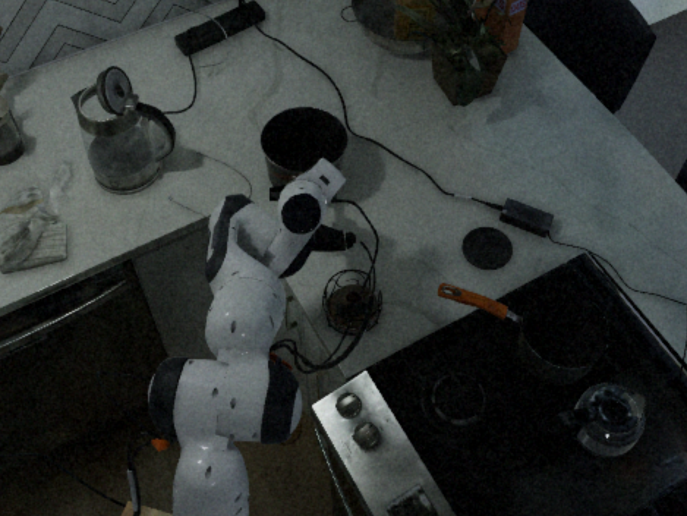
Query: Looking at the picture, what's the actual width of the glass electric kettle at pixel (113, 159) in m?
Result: I'd say 0.25 m.
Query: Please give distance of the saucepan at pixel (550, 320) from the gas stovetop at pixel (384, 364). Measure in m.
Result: It comes to 0.36 m.
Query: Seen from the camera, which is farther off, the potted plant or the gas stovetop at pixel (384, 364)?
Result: The potted plant is deeper.
